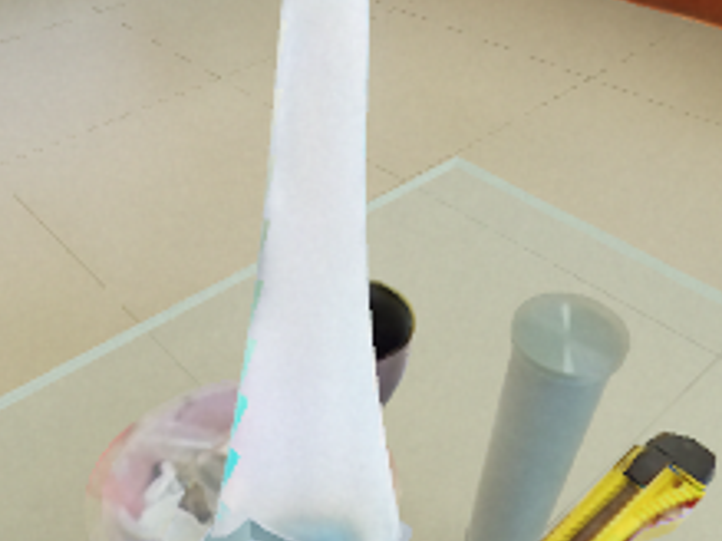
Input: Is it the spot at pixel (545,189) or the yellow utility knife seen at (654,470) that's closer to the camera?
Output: yellow utility knife seen at (654,470)
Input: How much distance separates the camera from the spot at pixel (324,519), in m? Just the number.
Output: 0.080
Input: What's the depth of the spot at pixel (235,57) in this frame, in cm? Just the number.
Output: 173.2
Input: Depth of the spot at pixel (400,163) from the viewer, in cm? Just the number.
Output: 136.0
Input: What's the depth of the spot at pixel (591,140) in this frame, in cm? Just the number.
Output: 142.8
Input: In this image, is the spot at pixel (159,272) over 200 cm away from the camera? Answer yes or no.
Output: No
